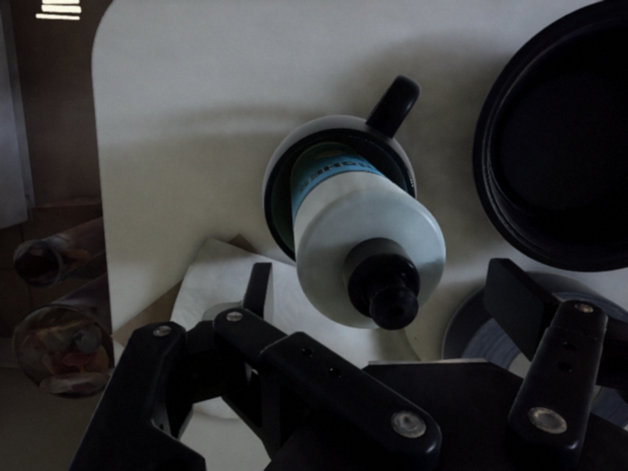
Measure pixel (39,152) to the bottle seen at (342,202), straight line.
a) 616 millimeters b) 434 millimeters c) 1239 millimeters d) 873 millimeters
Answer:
c)
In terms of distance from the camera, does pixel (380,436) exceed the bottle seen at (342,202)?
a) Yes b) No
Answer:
b)
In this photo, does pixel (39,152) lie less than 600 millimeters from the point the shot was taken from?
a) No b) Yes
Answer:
a)
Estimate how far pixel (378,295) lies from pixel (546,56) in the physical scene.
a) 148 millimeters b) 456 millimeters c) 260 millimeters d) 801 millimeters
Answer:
c)
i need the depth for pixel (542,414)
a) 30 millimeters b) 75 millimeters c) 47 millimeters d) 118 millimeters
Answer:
b)
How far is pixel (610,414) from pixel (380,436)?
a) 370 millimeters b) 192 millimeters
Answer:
a)
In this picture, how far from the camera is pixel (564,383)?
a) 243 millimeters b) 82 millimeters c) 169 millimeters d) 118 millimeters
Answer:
b)
